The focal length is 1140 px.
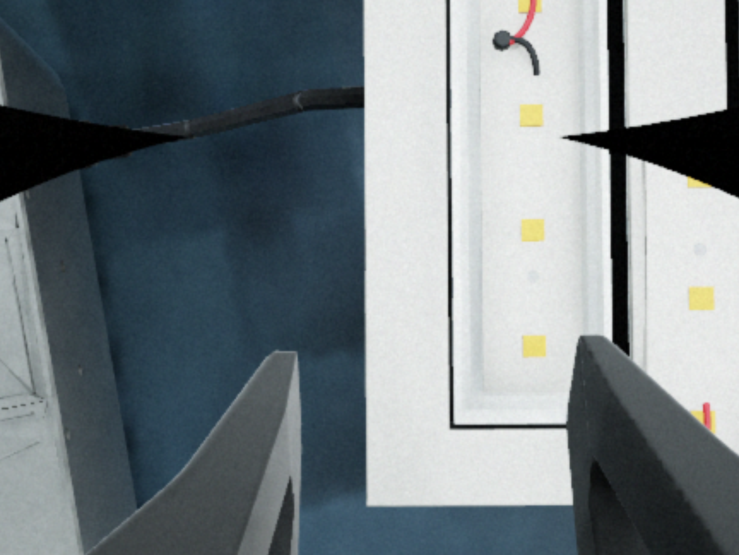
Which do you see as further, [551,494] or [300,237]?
[300,237]

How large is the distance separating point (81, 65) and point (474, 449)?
936 mm

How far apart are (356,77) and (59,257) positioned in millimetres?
335

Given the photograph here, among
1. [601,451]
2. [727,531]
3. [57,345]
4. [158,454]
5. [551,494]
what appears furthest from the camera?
[158,454]

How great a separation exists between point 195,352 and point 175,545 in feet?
3.112

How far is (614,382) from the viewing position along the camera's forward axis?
0.372ft

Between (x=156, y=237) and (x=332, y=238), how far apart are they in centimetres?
15.9

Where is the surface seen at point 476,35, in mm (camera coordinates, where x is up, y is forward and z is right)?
(42, 203, 19)

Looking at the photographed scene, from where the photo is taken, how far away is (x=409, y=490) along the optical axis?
0.184 meters

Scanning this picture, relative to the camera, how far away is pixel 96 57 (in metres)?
1.051

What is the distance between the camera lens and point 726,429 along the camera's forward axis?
0.602 ft

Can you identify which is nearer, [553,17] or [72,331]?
[553,17]

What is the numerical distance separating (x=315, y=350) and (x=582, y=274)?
834 mm

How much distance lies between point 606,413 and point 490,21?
0.105 m

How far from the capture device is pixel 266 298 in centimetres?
102.9

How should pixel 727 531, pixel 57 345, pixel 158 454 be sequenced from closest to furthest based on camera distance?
pixel 727 531 < pixel 57 345 < pixel 158 454

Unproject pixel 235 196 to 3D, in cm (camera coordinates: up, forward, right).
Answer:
(7.3, 103.8, -12.2)

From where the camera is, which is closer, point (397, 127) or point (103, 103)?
point (397, 127)

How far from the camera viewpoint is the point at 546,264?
197 millimetres

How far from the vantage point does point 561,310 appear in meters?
0.196

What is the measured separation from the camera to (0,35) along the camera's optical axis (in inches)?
32.27

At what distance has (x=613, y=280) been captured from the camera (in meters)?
0.190

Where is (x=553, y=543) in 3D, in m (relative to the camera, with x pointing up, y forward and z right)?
(-0.237, 1.006, 0.164)
